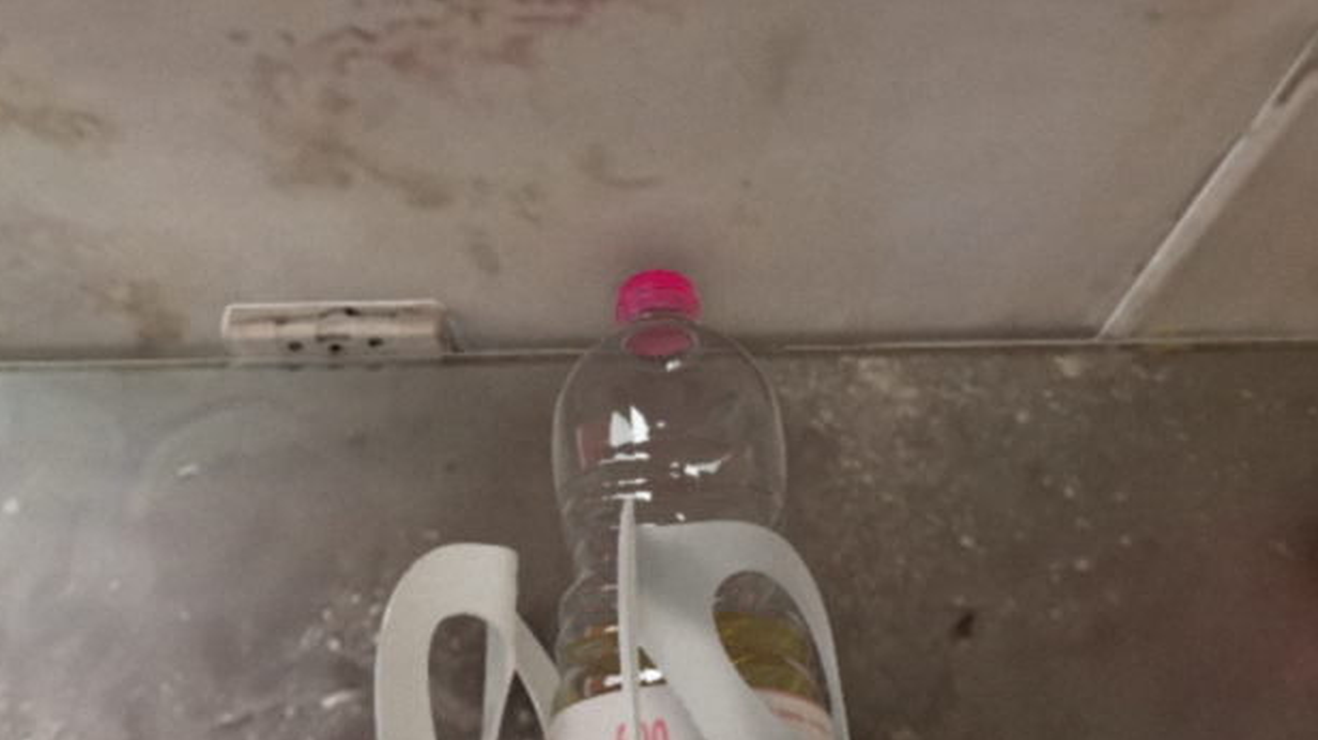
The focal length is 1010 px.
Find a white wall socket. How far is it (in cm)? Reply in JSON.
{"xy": [294, 324], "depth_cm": 36.7}
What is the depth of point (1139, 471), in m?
0.351
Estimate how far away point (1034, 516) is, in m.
0.342
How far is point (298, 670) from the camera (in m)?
0.314
